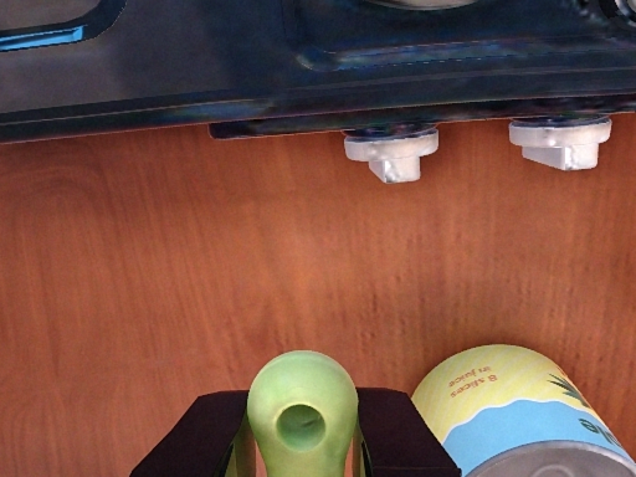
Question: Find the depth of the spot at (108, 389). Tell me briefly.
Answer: That's 20.9 cm.

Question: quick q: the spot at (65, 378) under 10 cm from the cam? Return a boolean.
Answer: False

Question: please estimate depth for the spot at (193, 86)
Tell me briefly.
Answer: Depth: 13.3 cm.

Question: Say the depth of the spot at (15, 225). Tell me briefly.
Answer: I'd estimate 19.0 cm.

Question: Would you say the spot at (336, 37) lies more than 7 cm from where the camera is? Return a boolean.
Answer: True

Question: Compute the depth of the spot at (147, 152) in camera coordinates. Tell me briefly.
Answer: The spot at (147, 152) sits about 18.3 cm away.

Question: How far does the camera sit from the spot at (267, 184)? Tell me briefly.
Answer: The camera is 18.6 cm from the spot at (267, 184).

